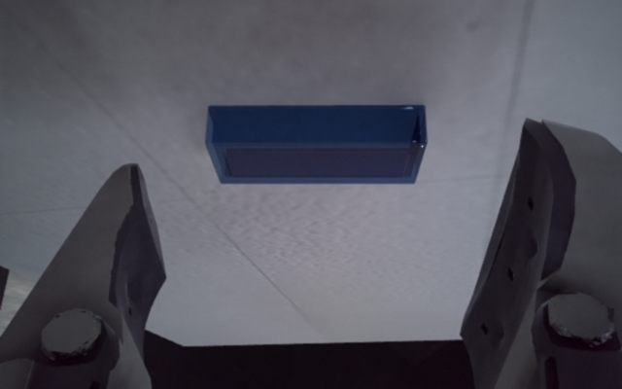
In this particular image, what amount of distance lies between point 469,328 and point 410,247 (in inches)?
3.71

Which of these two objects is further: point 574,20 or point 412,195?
point 412,195

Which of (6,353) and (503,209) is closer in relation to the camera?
(6,353)

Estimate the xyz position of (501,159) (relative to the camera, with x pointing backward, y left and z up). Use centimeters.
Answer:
(-15.6, -5.0, 0.9)

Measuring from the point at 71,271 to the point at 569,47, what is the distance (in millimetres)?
99

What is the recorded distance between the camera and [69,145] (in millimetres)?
153

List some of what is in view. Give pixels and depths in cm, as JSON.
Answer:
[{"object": "blue stamp cap", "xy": [324, 153], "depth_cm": 13.3}]

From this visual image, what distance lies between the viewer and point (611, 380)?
6.7 centimetres

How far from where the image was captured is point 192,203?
0.19 m

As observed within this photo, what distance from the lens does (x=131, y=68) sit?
0.12 meters

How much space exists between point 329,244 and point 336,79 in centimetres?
10.4

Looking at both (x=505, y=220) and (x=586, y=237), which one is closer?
(x=586, y=237)

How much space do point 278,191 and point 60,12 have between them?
0.08 metres

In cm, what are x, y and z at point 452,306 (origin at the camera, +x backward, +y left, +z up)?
(-30.5, -7.2, -5.8)

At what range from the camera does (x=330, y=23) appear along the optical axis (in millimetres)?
109

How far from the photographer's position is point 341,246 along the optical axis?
0.22 metres

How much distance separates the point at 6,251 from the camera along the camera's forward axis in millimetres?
232

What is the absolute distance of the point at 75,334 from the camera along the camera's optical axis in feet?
0.26
